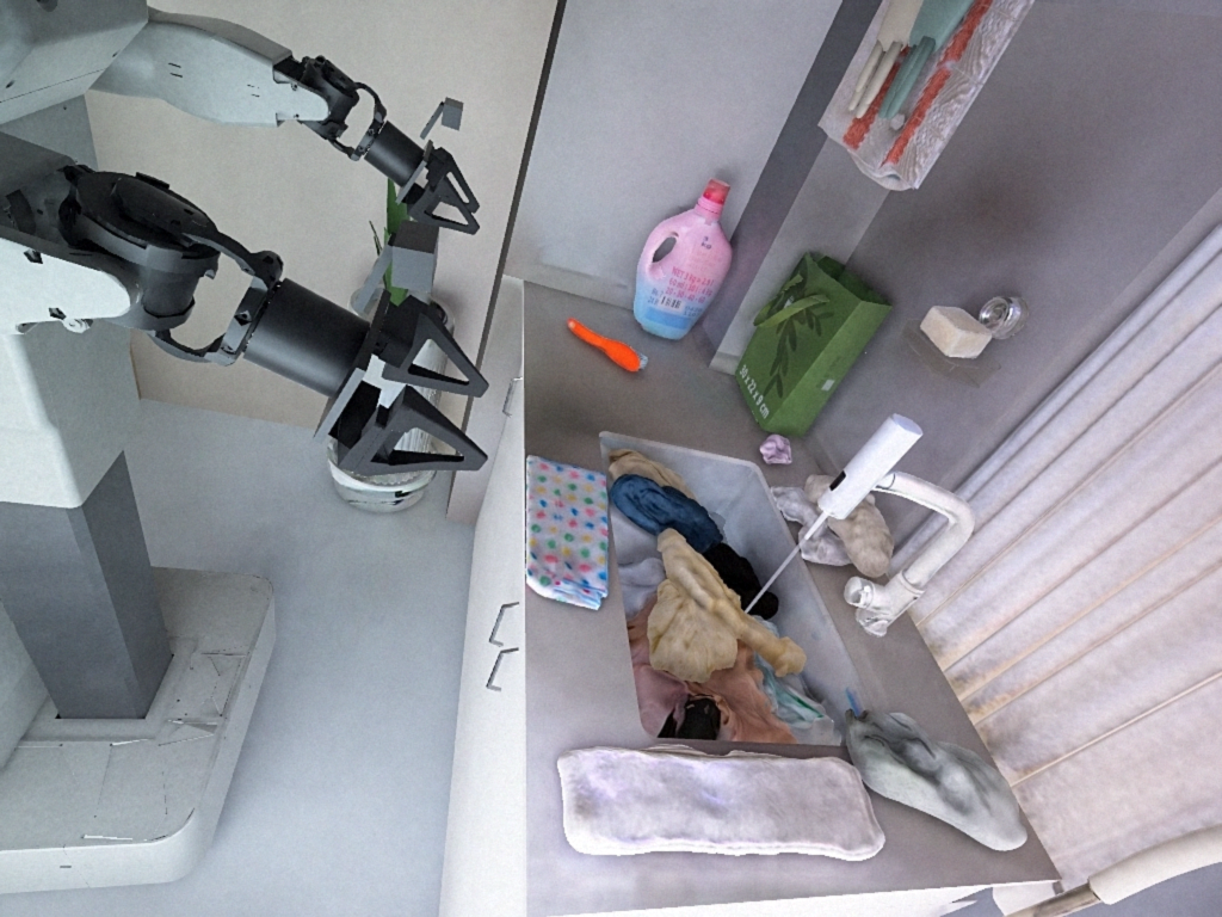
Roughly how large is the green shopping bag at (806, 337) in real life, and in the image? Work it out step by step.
True span: about 34.2 cm
Endpoints: (753, 414), (853, 271)
Span in the image = sqrt((853 - 753)^2 + (414 - 271)^2) = 174 px
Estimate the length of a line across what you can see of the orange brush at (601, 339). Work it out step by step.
True span: about 19.6 cm
Endpoints: (570, 318), (644, 368)
Span in the image = sqrt((644 - 570)^2 + (368 - 318)^2) = 89 px
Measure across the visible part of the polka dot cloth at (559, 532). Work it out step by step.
True span: about 11.2 cm
Endpoints: (526, 532), (607, 533)
Span in the image = sqrt((607 - 526)^2 + (533 - 532)^2) = 81 px
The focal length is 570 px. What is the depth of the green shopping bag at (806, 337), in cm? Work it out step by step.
Depth = focal length * true span / span in the image = 570 * 34.2 / 174 = 112.0 cm
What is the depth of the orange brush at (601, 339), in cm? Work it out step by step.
Depth = focal length * true span / span in the image = 570 * 19.6 / 89 = 125.5 cm
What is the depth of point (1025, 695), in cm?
71.9
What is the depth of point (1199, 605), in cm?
57.4
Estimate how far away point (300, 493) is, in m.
1.713
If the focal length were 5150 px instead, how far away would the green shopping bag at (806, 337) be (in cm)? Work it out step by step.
Depth = focal length * true span / span in the image = 5150 * 34.2 / 174 = 1012.2 cm
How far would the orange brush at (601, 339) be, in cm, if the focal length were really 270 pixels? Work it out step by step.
Depth = focal length * true span / span in the image = 270 * 19.6 / 89 = 59.5 cm
